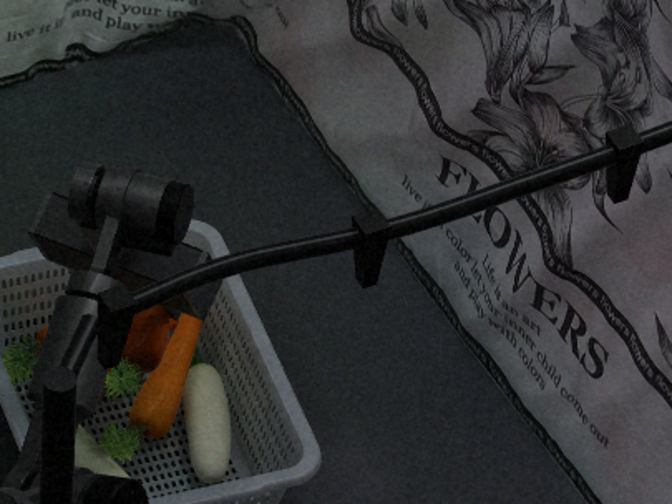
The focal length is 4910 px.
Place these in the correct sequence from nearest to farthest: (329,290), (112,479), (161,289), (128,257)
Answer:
1. (161,289)
2. (112,479)
3. (128,257)
4. (329,290)

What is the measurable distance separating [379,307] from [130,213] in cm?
56.6

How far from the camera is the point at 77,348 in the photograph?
11.476 ft

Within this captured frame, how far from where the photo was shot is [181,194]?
415.8 centimetres

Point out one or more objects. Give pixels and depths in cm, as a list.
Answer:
- white radish (206,450): 448.4 cm

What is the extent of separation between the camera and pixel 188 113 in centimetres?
484.6

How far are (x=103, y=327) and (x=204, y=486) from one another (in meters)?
0.979

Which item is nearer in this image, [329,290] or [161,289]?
[161,289]

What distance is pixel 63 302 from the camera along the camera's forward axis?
4.142m

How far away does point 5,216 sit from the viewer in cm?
473.2

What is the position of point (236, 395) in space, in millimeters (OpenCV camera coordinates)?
(-93, 134, 4588)

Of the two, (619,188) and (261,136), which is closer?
(619,188)

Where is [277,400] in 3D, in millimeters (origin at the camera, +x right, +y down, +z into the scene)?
(-53, 135, 4451)

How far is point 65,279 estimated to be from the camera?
457.0 cm

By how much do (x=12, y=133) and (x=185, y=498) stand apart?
23.50 inches

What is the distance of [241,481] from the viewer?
437.0cm

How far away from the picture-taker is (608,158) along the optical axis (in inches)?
144.44

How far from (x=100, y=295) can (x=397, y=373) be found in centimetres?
112.0
